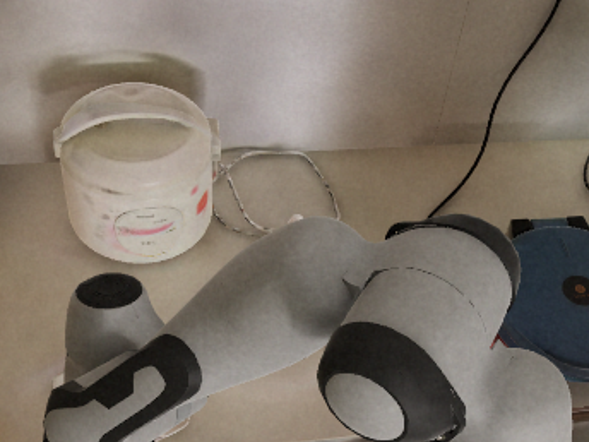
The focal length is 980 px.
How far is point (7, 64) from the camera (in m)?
1.528
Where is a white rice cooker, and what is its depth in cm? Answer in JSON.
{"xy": [127, 143], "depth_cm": 146.2}
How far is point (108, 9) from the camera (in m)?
1.486
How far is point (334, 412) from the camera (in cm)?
74.2
